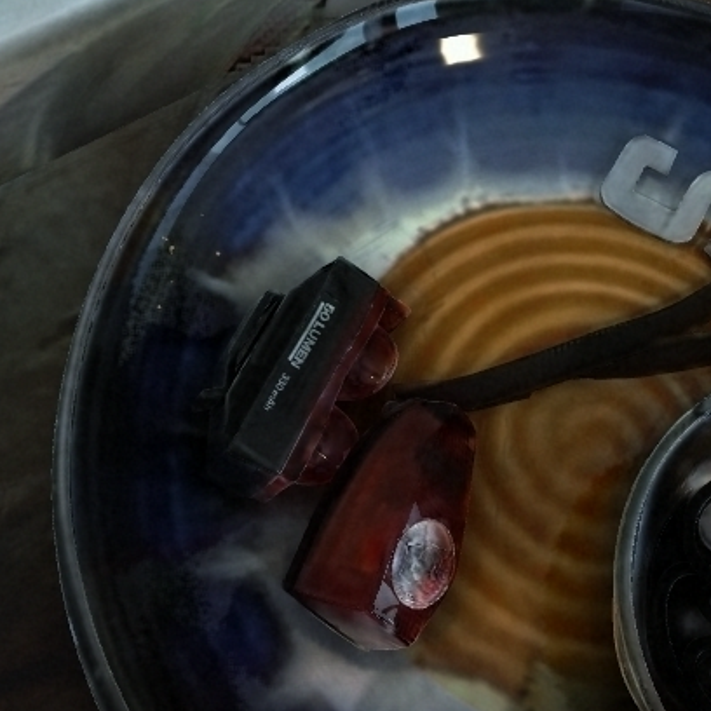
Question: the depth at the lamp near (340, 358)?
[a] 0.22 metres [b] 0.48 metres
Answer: [a] 0.22 metres

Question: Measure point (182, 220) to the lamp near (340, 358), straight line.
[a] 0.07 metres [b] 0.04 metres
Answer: [a] 0.07 metres

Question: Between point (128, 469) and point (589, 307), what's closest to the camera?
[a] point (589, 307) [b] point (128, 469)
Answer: [b] point (128, 469)

